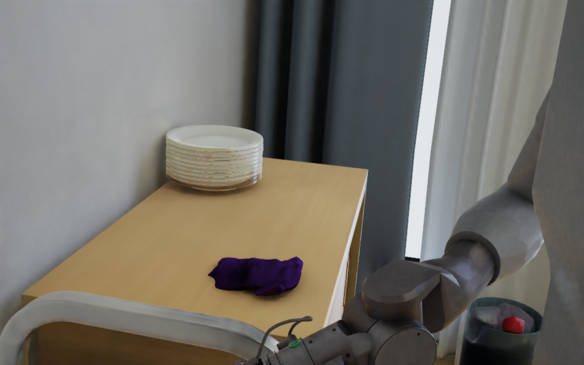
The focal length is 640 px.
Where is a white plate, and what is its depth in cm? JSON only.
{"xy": [183, 179], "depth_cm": 126.9}
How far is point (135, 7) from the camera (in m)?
1.13
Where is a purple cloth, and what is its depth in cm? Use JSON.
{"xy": [276, 278], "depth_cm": 88.2}
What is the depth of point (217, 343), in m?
0.70
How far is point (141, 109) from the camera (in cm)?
120.3
